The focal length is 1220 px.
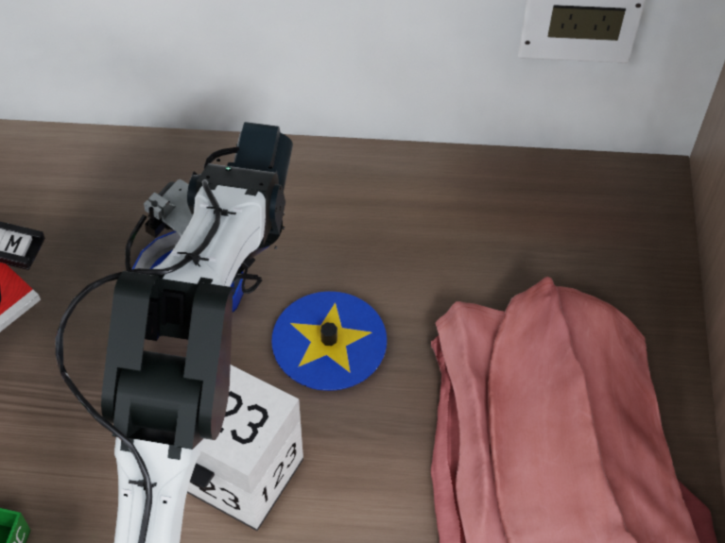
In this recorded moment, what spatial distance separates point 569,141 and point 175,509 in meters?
0.779

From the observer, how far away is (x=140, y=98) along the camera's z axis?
1.517 meters

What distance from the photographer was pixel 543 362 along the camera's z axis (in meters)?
1.300

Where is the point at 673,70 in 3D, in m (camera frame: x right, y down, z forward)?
(0.357, -0.231, 1.419)

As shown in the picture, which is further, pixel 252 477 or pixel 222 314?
pixel 252 477

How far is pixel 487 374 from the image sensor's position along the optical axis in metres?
1.312

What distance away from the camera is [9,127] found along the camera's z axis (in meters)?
1.556

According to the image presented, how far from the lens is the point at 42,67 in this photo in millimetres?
1482

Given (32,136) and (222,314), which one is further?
(32,136)

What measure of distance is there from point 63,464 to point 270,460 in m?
0.255

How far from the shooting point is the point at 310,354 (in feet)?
4.460

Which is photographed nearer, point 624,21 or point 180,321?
point 180,321

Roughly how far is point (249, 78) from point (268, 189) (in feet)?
1.251

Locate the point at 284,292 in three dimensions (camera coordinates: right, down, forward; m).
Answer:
(-0.092, 0.024, 1.416)

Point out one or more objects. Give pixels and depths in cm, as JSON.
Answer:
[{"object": "red cloth", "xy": [588, 476], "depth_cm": 122.1}, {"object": "round lid", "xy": [352, 347], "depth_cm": 136.5}]

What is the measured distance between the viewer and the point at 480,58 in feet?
4.665

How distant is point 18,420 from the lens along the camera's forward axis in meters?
1.318

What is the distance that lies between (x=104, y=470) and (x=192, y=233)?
371mm
